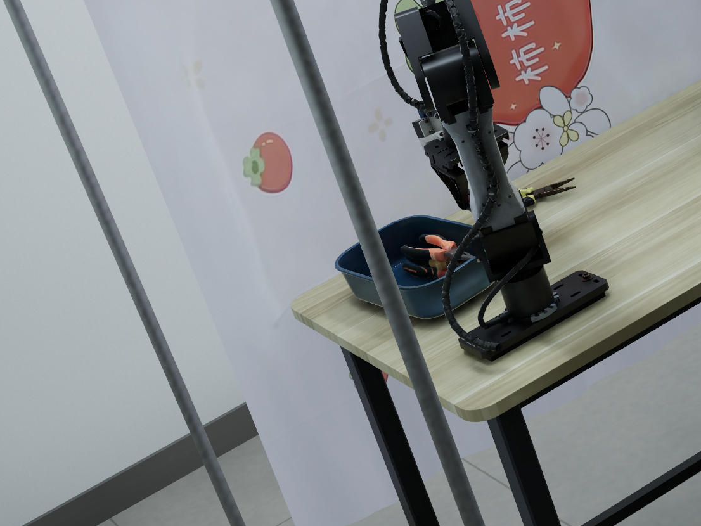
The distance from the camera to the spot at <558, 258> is 2.45 metres.
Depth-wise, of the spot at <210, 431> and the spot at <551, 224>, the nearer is the spot at <551, 224>.
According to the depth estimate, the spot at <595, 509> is 3.24 metres from the camera.
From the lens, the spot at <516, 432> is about 2.22 metres away.
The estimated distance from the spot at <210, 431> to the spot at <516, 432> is 1.75 metres.
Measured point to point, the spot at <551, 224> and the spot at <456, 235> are 0.14 metres apart.
